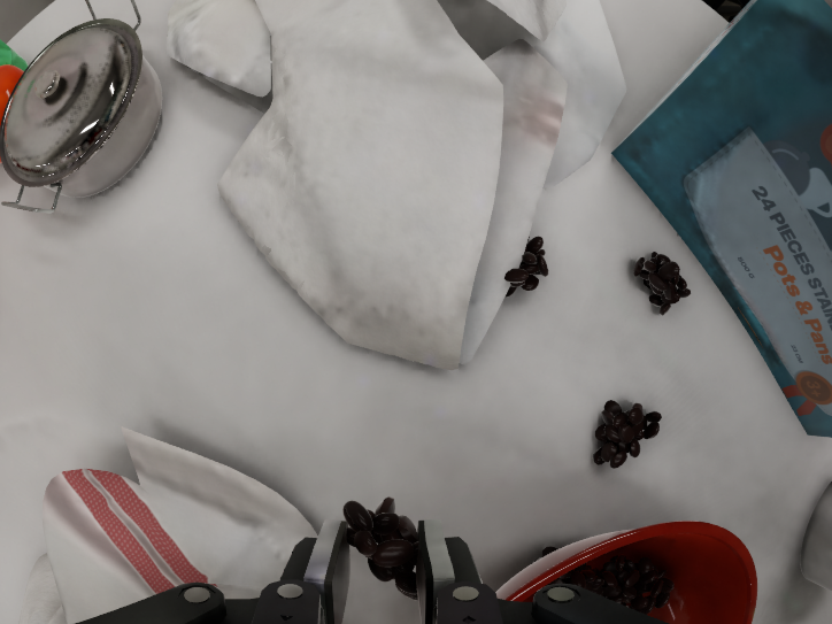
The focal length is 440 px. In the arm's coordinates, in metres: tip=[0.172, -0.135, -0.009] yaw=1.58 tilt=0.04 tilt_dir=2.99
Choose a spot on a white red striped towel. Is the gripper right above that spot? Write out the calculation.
White red striped towel: at (372, 44)
Where the gripper would land: (383, 480)
Gap right in the picture ~ -0.004 m
Gap up in the picture ~ 0.174 m
Picture right, in the arm's axes = (cos(yaw), sin(yaw)) = (cos(1.58), sin(1.58)) = (-0.009, 1.000)
Picture up, in the arm's axes = (-sin(yaw), cos(yaw)) = (-1.000, -0.009)
Move = gap right * picture right + gap up * picture up = -0.004 * (-0.009, 1.000) + 0.174 * (-1.000, -0.009) = (-0.174, -0.006) m
Goal = tip + move = (0.172, -0.135) + (-0.174, -0.006) = (-0.002, -0.141) m
Length of the move = sqrt((-0.174)**2 + (-0.006)**2) = 0.174 m
Lined up (within 0.02 m)? 0.174 >= 0.02, so no
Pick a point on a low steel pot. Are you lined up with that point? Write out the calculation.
Low steel pot: at (136, 125)
Where the gripper would land: (383, 480)
Gap right in the picture ~ -0.122 m
Gap up in the picture ~ 0.162 m
Picture right, in the arm's axes = (cos(yaw), sin(yaw)) = (cos(1.58), sin(1.58)) = (-0.009, 1.000)
Picture up, in the arm's axes = (-sin(yaw), cos(yaw)) = (-1.000, -0.009)
Move = gap right * picture right + gap up * picture up = -0.122 * (-0.009, 1.000) + 0.162 * (-1.000, -0.009) = (-0.161, -0.123) m
Goal = tip + move = (0.172, -0.135) + (-0.161, -0.123) = (0.011, -0.258) m
Length of the move = sqrt((-0.161)**2 + (-0.123)**2) = 0.203 m
Lined up (within 0.02 m)? 0.203 >= 0.02, so no
